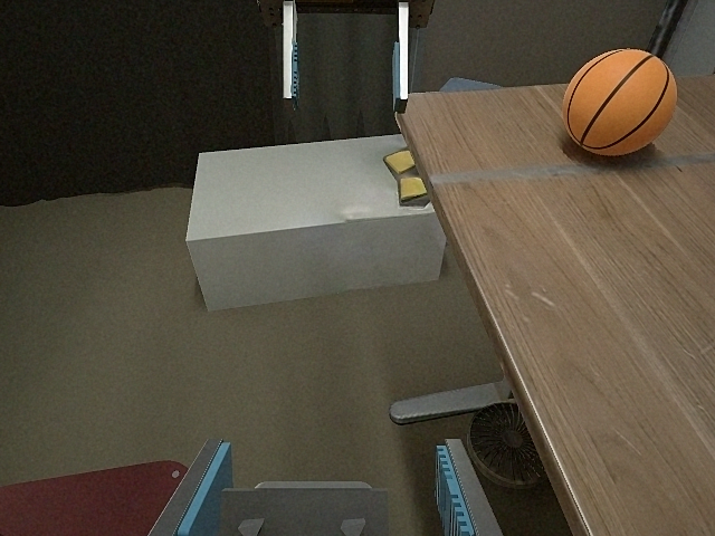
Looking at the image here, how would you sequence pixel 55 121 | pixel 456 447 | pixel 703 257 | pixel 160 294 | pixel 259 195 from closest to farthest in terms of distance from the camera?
pixel 456 447 < pixel 703 257 < pixel 259 195 < pixel 160 294 < pixel 55 121

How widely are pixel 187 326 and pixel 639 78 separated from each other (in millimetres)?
1323

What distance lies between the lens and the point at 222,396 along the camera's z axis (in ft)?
4.393

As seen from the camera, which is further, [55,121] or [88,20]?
[55,121]

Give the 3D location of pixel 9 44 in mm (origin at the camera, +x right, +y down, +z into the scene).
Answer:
(-1084, -698, 1553)

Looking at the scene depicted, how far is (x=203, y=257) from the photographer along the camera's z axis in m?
1.391

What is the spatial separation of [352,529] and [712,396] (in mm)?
418

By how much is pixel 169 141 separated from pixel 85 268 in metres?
0.548

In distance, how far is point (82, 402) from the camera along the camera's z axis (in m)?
1.323

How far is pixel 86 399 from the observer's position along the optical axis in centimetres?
133.0

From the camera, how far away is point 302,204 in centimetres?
145.1

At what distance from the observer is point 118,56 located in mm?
1629

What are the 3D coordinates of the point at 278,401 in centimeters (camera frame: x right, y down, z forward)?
(-21.0, 35.6, 133.1)

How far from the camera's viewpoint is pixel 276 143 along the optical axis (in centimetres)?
200.3

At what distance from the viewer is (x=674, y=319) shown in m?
0.440

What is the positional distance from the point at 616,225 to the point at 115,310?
145.3cm

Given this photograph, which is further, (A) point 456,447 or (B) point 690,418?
(B) point 690,418

